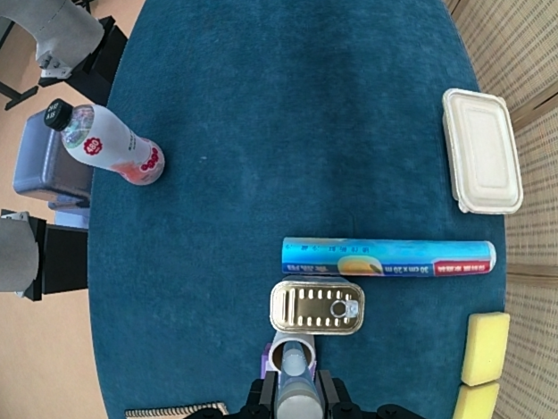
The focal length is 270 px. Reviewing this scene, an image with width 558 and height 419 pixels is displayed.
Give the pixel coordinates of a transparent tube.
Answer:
(296, 369)

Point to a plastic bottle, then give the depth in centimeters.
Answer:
(144, 163), 33.2 centimeters

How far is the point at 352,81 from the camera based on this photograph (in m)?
0.383

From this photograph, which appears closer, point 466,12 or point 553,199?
point 553,199

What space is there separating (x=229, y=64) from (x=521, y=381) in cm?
106.5

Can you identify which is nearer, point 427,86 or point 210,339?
point 210,339

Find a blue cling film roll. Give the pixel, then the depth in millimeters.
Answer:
(437, 253), 296 millimeters

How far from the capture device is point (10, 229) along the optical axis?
0.335 metres

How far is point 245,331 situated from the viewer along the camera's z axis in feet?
1.131

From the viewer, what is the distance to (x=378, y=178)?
0.357 meters

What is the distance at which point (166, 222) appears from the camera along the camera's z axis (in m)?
0.379

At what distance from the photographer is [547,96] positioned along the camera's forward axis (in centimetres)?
44.2

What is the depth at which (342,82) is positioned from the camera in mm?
384

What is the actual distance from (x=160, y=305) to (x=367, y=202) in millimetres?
337

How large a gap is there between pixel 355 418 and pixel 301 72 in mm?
434

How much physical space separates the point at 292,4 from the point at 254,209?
408mm

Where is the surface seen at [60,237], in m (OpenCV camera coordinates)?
(-0.469, 0.054, 0.444)

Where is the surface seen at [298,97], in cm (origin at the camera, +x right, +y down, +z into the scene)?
(2.9, -17.0, 38.7)

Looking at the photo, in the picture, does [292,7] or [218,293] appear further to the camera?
[292,7]

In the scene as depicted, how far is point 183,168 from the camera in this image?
0.388 meters
